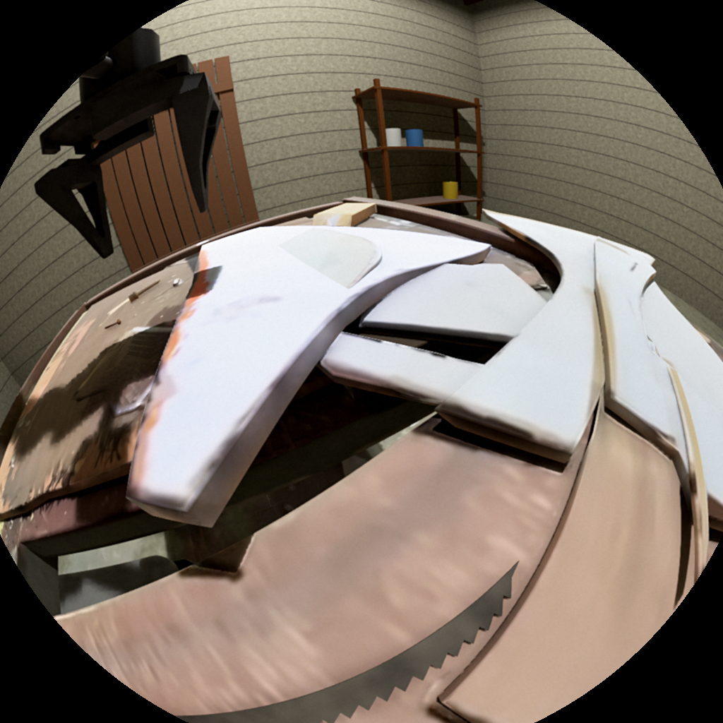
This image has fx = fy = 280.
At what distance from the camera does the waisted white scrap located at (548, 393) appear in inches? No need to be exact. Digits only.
3
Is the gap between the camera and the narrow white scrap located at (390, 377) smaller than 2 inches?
no
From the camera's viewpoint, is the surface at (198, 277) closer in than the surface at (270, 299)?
no
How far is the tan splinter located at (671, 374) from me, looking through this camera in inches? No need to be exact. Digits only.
2
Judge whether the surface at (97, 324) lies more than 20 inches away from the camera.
no
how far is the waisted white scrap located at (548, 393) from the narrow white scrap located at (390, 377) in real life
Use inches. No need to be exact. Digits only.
2
